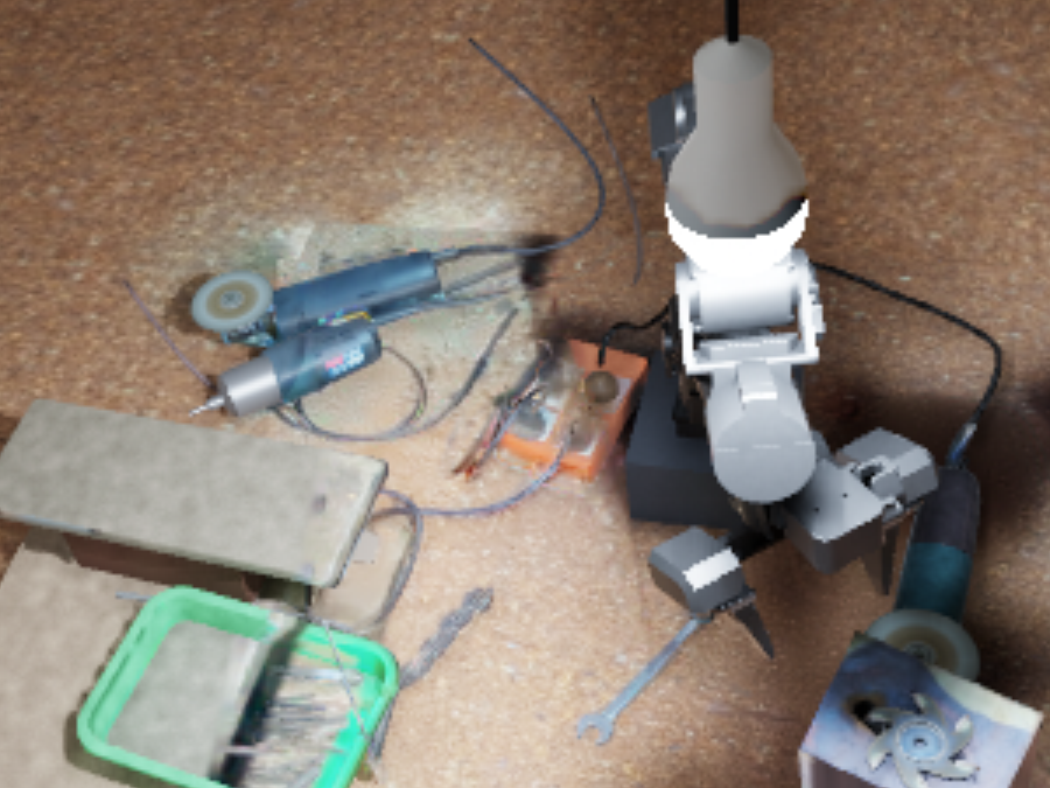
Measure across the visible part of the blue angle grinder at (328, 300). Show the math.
True size ~ 27.4 cm
Endpoints: (193, 316), (440, 288)
Size in pixels = sqrt((440 - 193)**2 + (316 - 288)**2) = 249 px
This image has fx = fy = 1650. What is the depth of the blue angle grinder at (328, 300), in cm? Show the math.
Distance from the camera = focal length * true size / size in pixels = 1650 * 27.4 / 249 = 181.6 cm
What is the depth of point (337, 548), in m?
1.51
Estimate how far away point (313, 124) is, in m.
2.11
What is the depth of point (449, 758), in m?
1.47
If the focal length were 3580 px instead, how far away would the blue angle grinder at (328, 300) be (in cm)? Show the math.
Distance from the camera = focal length * true size / size in pixels = 3580 * 27.4 / 249 = 393.9 cm
